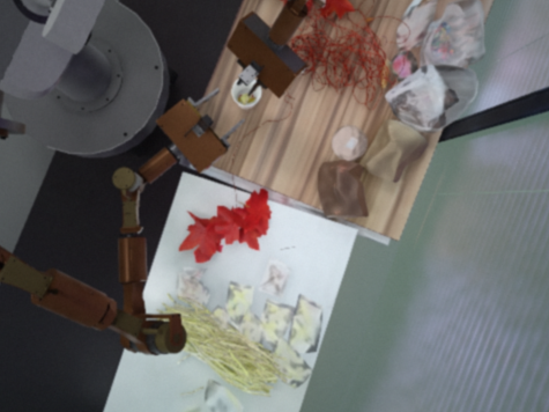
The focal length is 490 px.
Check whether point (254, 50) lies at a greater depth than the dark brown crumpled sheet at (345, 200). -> No
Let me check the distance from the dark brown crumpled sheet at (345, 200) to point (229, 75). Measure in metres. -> About 0.43 m, straight-line.
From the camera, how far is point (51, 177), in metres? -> Roughly 1.93 m.
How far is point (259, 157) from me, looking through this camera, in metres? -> The camera is 1.23 m from point (259, 157).
